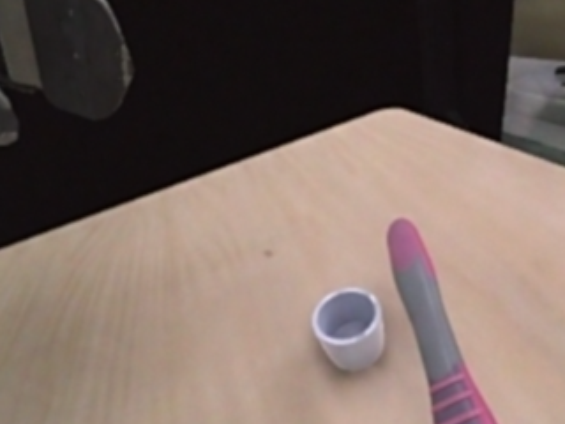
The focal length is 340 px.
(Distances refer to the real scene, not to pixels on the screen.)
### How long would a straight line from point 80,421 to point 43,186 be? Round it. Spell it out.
fifty-three inches

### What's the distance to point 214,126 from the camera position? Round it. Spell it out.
fifty-one inches

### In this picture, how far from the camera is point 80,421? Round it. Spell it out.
seven inches

